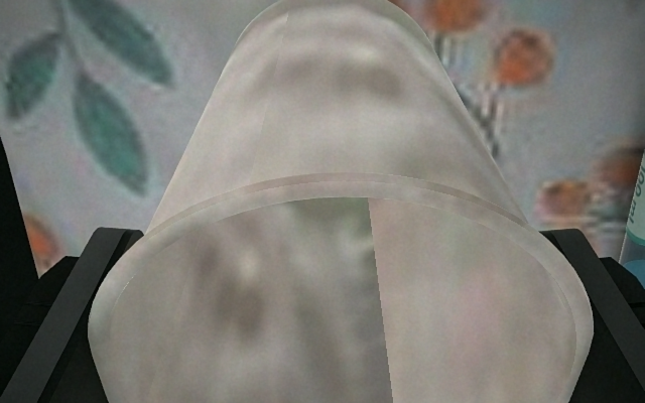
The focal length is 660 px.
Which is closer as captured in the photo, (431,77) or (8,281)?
(431,77)

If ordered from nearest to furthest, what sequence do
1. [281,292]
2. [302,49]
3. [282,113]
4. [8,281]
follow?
1. [282,113]
2. [302,49]
3. [281,292]
4. [8,281]

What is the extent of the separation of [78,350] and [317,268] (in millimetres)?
76

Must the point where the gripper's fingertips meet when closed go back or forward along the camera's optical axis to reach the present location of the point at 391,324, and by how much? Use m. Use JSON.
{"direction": "forward", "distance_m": 0.024}

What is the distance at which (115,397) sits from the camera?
0.343 ft

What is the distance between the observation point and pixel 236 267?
14.9 cm

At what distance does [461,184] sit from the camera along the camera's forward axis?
0.088 metres

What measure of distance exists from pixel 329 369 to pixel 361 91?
0.065 metres

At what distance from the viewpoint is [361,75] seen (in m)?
0.110

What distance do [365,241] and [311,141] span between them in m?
0.078

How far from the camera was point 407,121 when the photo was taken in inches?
3.89

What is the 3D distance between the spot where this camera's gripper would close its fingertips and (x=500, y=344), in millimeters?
35

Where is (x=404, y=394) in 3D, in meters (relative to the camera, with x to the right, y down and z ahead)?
(0.017, 0.039, 0.134)

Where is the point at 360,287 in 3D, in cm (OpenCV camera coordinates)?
(0.9, 2.0, 15.6)

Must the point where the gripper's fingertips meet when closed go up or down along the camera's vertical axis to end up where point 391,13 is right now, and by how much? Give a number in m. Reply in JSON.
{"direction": "up", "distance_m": 0.050}

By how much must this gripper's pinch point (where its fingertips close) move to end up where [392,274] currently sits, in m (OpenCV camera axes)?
(0.014, 0.008, 0.033)

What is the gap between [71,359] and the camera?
0.297 feet

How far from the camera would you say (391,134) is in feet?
0.307

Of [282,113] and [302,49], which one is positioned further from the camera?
[302,49]

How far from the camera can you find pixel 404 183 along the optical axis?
7.8cm

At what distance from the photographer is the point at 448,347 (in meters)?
0.135

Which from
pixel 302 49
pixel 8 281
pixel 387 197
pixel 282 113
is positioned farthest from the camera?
pixel 8 281

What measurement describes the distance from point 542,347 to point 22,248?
52.9cm

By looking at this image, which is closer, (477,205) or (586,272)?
(477,205)

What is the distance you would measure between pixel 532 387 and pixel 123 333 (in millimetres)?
68

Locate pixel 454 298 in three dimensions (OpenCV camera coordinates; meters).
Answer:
(0.028, 0.020, 0.140)
